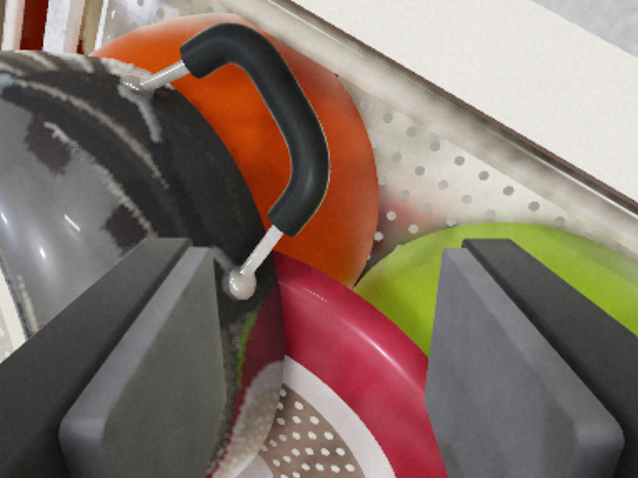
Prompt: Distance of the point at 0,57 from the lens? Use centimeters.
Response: approximately 17 cm

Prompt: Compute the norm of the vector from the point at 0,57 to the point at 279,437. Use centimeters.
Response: approximately 20 cm

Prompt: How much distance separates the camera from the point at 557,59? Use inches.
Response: approximately 4 in

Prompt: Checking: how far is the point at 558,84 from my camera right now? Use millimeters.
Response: approximately 98 mm

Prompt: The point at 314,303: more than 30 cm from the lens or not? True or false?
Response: false

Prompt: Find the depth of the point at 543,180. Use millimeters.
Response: approximately 138 mm

